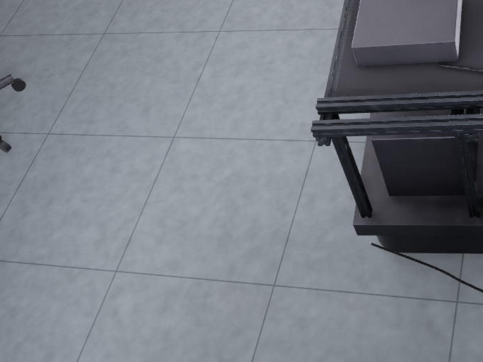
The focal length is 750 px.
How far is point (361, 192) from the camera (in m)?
2.141
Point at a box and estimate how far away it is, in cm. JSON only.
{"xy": [426, 5], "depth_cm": 192.6}
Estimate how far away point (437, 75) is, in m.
1.862
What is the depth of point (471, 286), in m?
2.298
